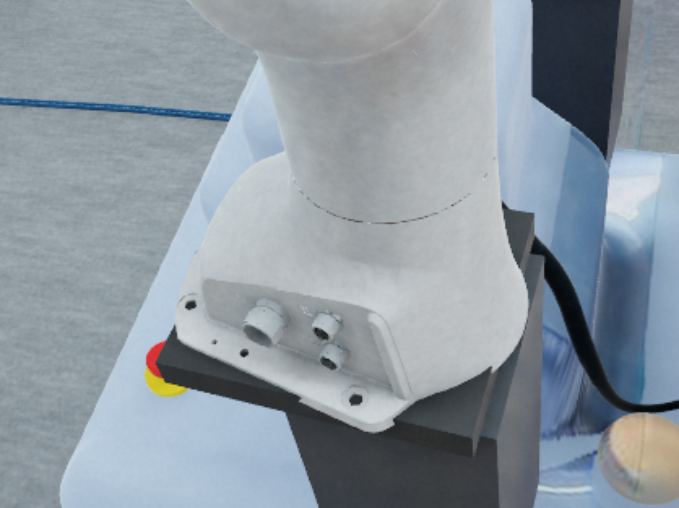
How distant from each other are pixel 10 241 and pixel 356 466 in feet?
4.000

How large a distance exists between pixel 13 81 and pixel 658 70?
129.1 cm

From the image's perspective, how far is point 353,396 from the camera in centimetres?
57.2

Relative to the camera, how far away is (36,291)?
1.628m

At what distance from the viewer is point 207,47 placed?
6.525 feet

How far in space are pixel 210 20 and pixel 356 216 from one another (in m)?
0.178

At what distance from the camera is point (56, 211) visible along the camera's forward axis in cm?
174.3

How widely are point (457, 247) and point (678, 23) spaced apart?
151.0 centimetres

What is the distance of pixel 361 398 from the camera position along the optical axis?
22.47 inches

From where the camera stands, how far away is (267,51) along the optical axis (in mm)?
319

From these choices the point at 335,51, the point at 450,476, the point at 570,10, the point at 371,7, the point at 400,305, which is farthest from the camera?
the point at 570,10

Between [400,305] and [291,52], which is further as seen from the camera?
[400,305]

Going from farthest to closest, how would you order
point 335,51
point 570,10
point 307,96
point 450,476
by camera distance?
point 570,10 > point 450,476 > point 307,96 > point 335,51

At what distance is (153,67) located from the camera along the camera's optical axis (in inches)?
77.68

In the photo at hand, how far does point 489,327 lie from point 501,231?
58 mm

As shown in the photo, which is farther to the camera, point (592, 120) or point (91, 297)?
point (91, 297)

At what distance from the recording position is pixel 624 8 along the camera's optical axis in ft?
3.143

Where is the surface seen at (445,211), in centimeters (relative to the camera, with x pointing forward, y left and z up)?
(47.7, -5.2, 2.1)

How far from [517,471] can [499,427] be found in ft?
0.485

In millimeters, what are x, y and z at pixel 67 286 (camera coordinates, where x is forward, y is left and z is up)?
(1625, 460, -55)

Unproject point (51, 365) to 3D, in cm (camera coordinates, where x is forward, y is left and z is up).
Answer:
(152.4, 45.6, -17.7)

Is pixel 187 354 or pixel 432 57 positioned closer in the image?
pixel 432 57

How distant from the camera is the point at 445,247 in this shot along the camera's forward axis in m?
0.496
